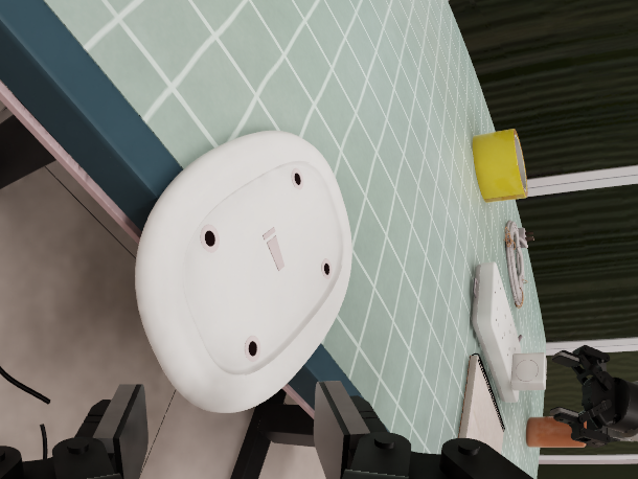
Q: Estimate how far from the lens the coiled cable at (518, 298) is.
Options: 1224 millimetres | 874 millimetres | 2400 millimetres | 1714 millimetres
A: 874 millimetres
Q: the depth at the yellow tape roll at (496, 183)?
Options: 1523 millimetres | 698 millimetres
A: 698 millimetres
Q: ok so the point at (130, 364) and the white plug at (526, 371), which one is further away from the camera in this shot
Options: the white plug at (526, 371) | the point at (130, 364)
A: the point at (130, 364)
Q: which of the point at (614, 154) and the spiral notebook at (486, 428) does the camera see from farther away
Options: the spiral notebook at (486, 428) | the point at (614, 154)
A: the point at (614, 154)
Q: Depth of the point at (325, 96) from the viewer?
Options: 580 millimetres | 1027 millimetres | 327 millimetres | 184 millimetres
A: 327 millimetres
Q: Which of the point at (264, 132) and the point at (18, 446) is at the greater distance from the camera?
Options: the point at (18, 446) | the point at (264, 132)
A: the point at (18, 446)
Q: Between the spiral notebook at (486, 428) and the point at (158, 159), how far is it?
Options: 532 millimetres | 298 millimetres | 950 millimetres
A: 532 millimetres
